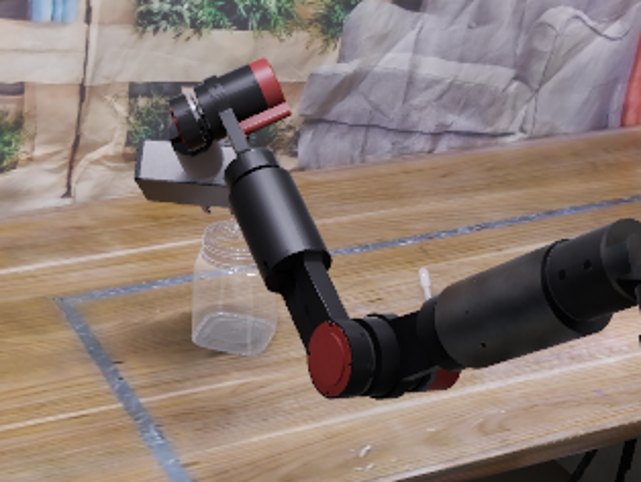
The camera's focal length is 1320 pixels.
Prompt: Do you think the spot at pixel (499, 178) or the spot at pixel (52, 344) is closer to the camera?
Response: the spot at pixel (52, 344)

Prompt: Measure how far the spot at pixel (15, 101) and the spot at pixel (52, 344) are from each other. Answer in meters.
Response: approximately 0.39 meters

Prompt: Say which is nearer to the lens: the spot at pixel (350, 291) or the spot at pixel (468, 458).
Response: the spot at pixel (468, 458)

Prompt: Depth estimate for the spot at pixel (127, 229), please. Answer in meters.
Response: approximately 1.77 meters

